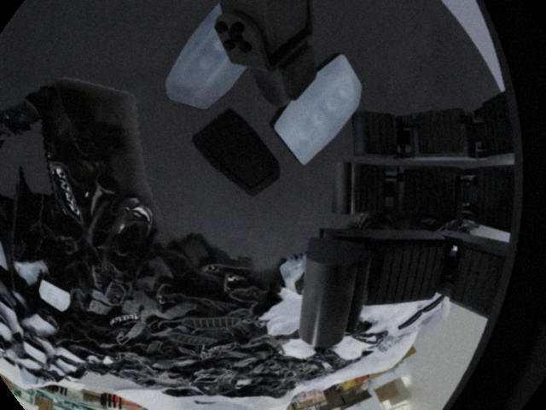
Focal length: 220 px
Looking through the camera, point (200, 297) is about 167 mm away.
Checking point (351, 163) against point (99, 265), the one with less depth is point (351, 163).
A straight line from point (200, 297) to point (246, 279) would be 43 mm long.
